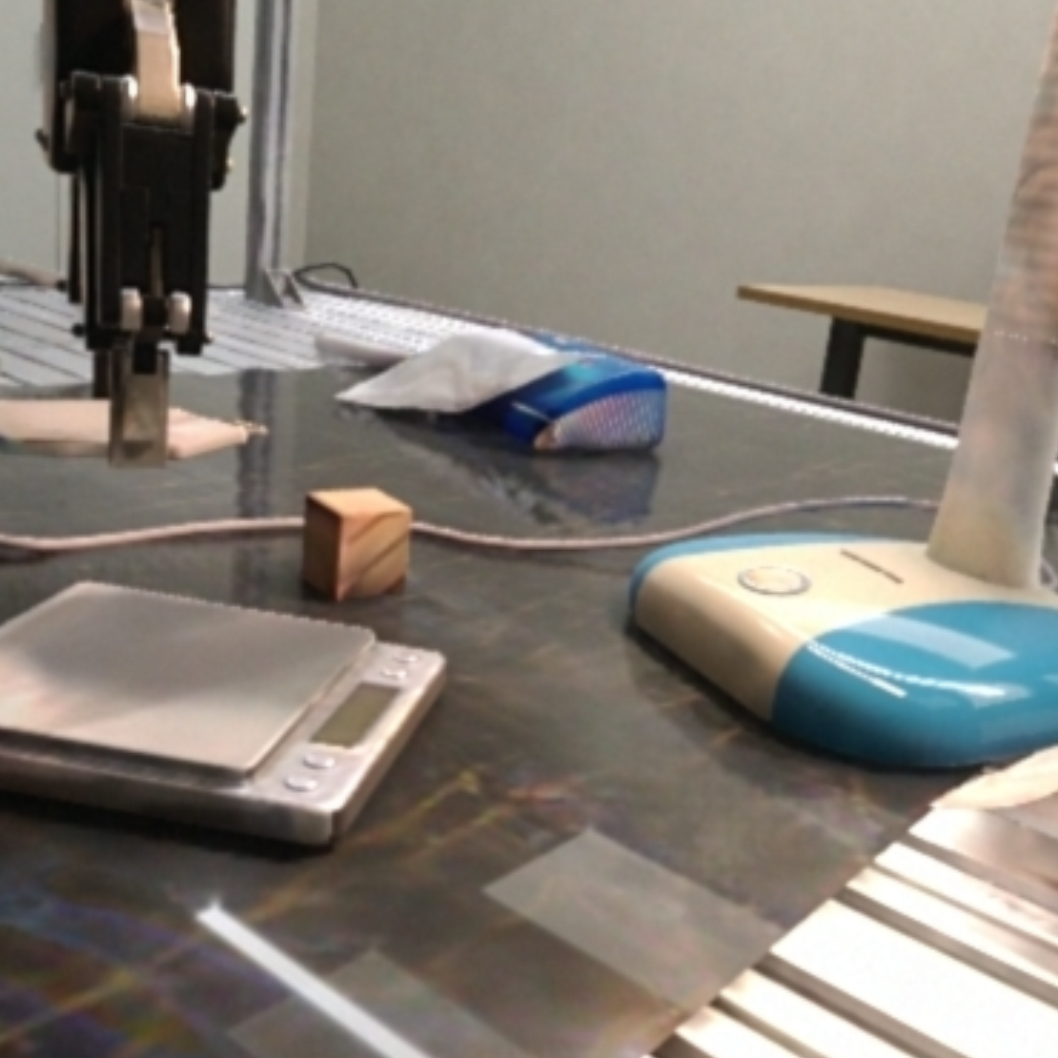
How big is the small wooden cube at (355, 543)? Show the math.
Physical size ~ 4.4 cm
Edge pixels: (352, 599), (358, 489)
Size in the image = sqrt((358 - 352)**2 + (599 - 489)**2) = 110 px
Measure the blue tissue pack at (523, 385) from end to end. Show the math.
Physical size ~ 17.7 cm
Edge pixels: (412, 357), (665, 422)
Size in the image = sqrt((665 - 412)**2 + (422 - 357)**2) = 261 px
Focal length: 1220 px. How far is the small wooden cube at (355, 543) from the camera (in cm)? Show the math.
Depth = focal length * physical size / size in the image = 1220 * 4.4 / 110 = 48.8 cm
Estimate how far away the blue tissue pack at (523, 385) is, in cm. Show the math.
Depth = focal length * physical size / size in the image = 1220 * 17.7 / 261 = 82.7 cm
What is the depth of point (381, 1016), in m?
0.243
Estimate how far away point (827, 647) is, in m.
0.395
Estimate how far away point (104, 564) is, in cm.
46.1
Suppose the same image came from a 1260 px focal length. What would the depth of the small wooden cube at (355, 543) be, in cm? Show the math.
Depth = focal length * physical size / size in the image = 1260 * 4.4 / 110 = 50.4 cm
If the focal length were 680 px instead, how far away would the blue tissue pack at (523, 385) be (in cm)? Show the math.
Depth = focal length * physical size / size in the image = 680 * 17.7 / 261 = 46.1 cm
